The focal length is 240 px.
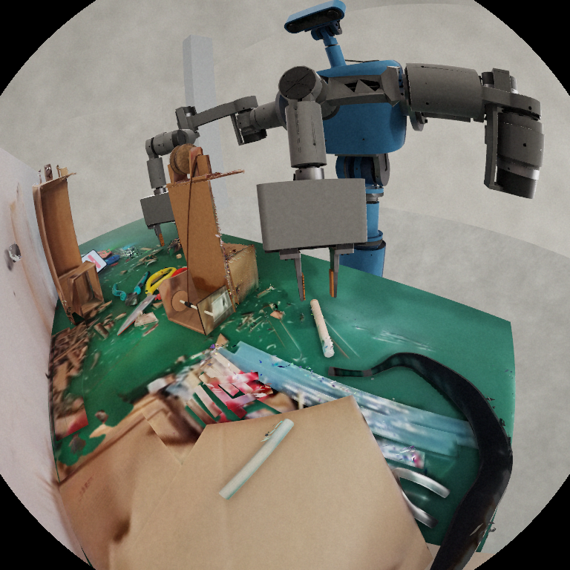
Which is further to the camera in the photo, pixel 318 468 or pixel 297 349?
pixel 297 349

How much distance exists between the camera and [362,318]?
0.344 meters

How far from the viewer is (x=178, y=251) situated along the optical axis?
2.236 feet

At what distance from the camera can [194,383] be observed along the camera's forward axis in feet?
0.853

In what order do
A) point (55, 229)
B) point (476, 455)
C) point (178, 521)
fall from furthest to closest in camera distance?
point (55, 229) → point (476, 455) → point (178, 521)

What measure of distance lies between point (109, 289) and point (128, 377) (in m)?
0.357

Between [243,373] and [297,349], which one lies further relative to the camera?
[297,349]

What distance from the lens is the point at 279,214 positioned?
27.3 centimetres

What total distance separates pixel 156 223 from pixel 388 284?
0.635 meters

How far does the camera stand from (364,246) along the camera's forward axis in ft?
2.237

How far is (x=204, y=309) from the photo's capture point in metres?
0.328

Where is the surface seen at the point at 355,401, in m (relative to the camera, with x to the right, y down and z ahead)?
(0.073, 0.121, 0.215)

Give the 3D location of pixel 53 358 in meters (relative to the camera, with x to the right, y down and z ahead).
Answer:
(-0.444, 0.141, 0.278)

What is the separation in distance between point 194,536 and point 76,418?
220 millimetres

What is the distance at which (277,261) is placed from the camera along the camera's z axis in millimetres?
545

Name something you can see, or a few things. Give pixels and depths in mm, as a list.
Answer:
- long black curved band (471, 398): 169 mm
- tall cardboard tower (72, 263): 394 mm
- flat cardboard sheet (130, 500): 119 mm
- cardboard tower model (190, 303): 343 mm
- long blue strips (292, 381): 254 mm
- off-white slim cylinder (325, 343): 290 mm

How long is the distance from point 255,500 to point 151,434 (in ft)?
0.436

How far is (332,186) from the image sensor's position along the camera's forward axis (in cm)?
26.4
